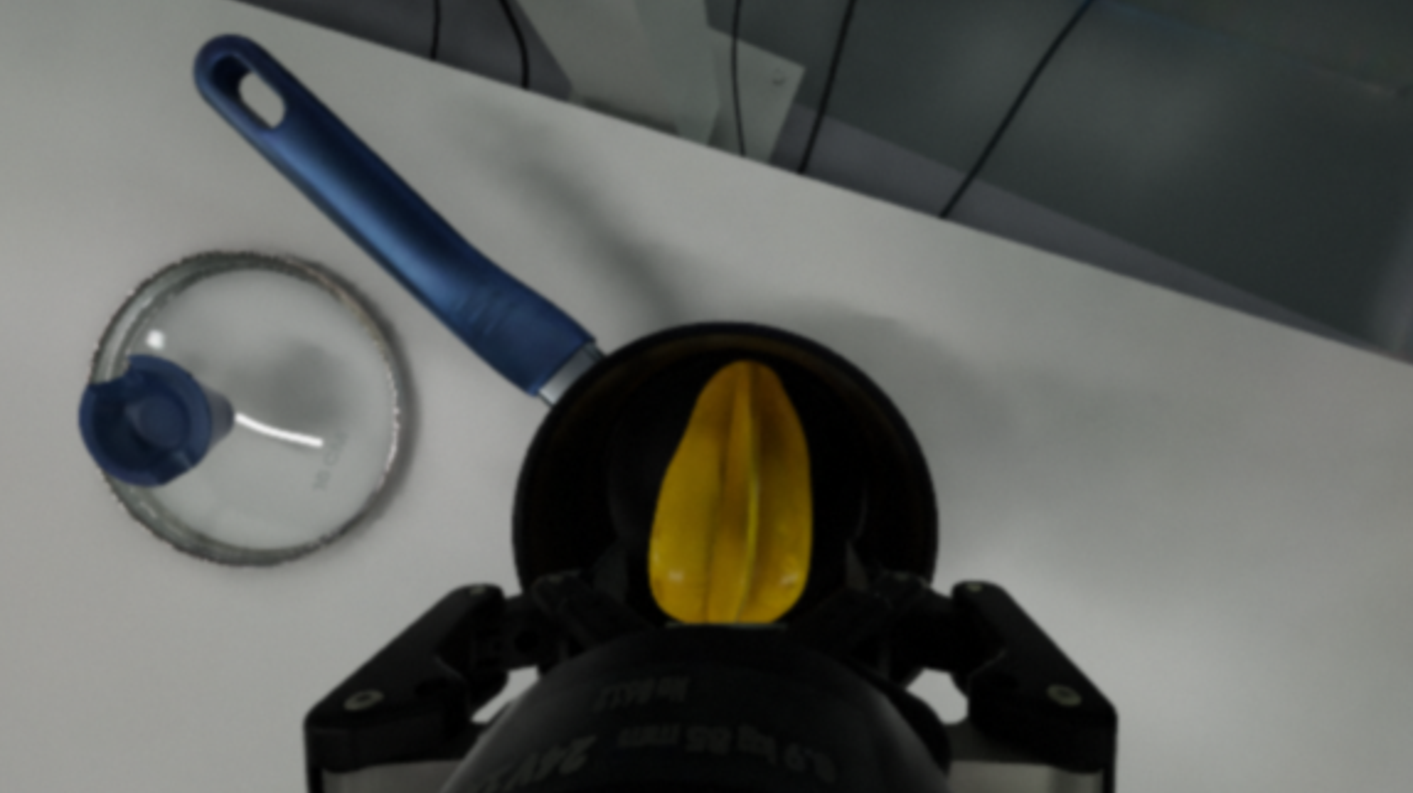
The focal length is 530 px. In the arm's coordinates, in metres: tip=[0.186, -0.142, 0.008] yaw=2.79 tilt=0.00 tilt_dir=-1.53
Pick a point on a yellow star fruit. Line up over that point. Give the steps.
Yellow star fruit: pixel (710, 550)
Where the gripper would land: (739, 539)
Offset right in the picture ~ -0.014 m
Offset up in the picture ~ -0.011 m
Picture right, in the arm's axes = (cos(yaw), sin(yaw)) = (cos(2.79), sin(2.79)) = (-0.939, 0.344)
Picture up, in the arm's axes = (-sin(yaw), cos(yaw)) = (-0.344, -0.939)
Move = offset right * picture right + offset up * picture up = -0.014 * (-0.939, 0.344) + (-0.011) * (-0.344, -0.939) = (0.017, 0.006) m
New position = tip + move = (0.186, -0.142) + (0.017, 0.006) = (0.203, -0.136) m
Distance to move = sqrt(0.017**2 + 0.006**2) = 0.018 m
Lined up already (within 0.02 m)? 0.018 < 0.02, so yes
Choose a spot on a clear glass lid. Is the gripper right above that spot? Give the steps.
Clear glass lid: pixel (227, 350)
Where the gripper would land: (739, 539)
Offset right in the picture ~ -0.264 m
Offset up in the picture ~ 0.080 m
Picture right, in the arm's axes = (cos(yaw), sin(yaw)) = (cos(2.79), sin(2.79)) = (-0.939, 0.344)
Picture up, in the arm's axes = (-sin(yaw), cos(yaw)) = (-0.344, -0.939)
Move = offset right * picture right + offset up * picture up = -0.264 * (-0.939, 0.344) + 0.080 * (-0.344, -0.939) = (0.220, -0.166) m
New position = tip + move = (0.186, -0.142) + (0.220, -0.166) = (0.406, -0.308) m
Distance to move = sqrt(0.220**2 + (-0.166)**2) = 0.276 m
Lined up (within 0.02 m)? 0.276 >= 0.02, so no
